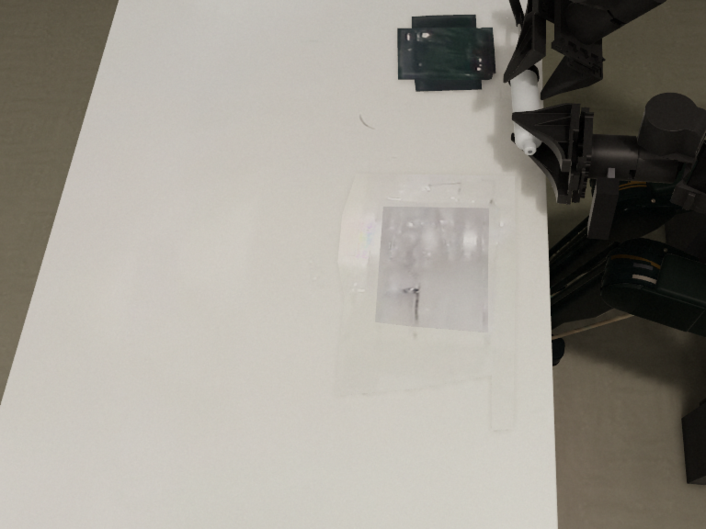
Q1. Say the depth of the clear plastic sheet seen at 440,321.
A1. 36.8 inches

Q2. Which object lies further away from the lens, the dark cross-shaped sheet seen at 424,61 or the point at 352,320?
A2. the dark cross-shaped sheet seen at 424,61

Q3. I'm wondering how far the point at 362,346 is from the clear plastic sheet seen at 440,321.
A3. 4.2 inches

Q4. Tell me how far into the scene the point at 295,312 sits, measured from the camera.
A4. 37.6 inches

Q5. As seen in the photo, which lies farther from the camera: the point at 438,456 or the point at 497,159?
A5. the point at 497,159

Q6. When you look at this picture and think about how far things are from the camera, which would you say is nearer, the point at 149,61 or the point at 396,239?
A6. the point at 396,239

Q7. Guess how far the point at 362,346 is from the lens.
A7. 36.5 inches

